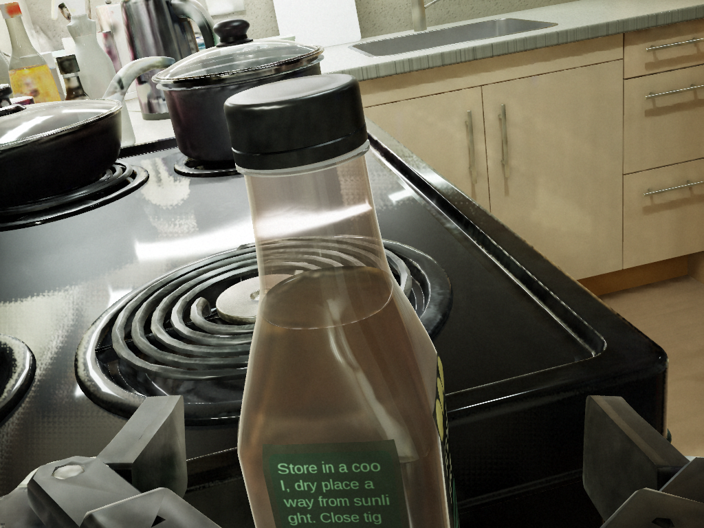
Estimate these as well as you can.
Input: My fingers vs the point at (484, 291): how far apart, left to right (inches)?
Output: right: 2.9 in
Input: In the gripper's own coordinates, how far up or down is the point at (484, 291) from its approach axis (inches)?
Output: down: 0.9 in
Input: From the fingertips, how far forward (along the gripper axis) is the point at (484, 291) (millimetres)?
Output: about 261 mm
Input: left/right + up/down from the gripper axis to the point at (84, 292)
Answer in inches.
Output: left: 8.1 in; down: 1.7 in
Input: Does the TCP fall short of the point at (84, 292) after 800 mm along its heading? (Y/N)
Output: N
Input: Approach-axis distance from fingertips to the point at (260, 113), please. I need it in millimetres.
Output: about 28 mm
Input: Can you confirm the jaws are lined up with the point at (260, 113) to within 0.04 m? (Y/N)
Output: N
